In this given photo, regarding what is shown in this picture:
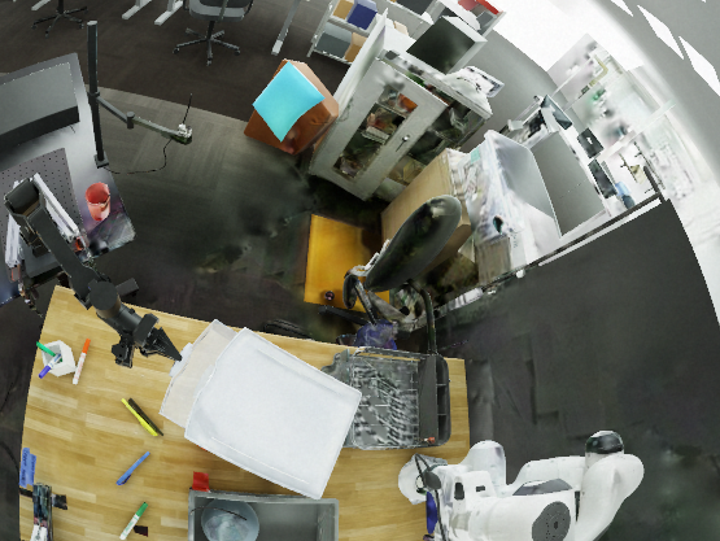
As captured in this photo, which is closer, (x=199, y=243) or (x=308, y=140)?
(x=199, y=243)

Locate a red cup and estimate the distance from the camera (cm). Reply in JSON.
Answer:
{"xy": [95, 206], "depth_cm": 81.7}

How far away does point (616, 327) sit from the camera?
0.842 meters

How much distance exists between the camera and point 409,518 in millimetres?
957

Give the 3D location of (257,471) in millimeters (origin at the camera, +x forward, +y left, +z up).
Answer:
(588, 203, -403)

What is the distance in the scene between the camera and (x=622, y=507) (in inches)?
24.57

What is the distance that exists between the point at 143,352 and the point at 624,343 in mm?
1276

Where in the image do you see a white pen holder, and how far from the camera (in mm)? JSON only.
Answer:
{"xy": [68, 365], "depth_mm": 633}

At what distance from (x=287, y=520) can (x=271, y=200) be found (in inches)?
72.98

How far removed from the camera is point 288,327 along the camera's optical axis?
186.9 centimetres

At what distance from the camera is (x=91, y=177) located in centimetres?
91.7

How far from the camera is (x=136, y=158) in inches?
71.18

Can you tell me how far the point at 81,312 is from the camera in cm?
76.3

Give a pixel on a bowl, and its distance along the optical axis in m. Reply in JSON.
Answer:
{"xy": [225, 522], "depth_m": 0.648}

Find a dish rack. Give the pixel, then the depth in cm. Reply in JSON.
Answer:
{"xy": [432, 418], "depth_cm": 102.2}

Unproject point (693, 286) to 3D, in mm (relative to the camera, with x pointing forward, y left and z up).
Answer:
(631, -917, -45)

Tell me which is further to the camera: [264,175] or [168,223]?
[264,175]

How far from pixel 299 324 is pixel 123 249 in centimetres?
108.4

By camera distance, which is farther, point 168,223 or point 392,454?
point 168,223

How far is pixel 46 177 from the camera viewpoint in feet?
2.654

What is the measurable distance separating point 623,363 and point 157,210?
228.1 centimetres

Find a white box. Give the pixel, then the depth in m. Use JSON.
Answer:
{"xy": [284, 397], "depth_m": 0.685}
